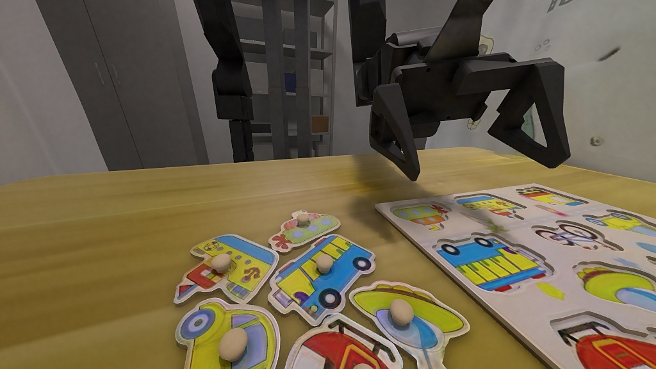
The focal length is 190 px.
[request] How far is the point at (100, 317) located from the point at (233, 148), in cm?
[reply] Roughly 67.4 cm.
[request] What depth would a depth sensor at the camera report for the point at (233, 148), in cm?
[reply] The camera is 70.9 cm from the point at (233, 148).
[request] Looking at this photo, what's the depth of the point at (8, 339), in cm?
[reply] I'd say 9.6 cm.
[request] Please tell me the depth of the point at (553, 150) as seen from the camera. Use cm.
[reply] 14.3 cm.
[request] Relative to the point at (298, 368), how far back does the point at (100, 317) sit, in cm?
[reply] by 2.1 cm
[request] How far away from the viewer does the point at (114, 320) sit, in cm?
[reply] Looks like 10.5 cm.
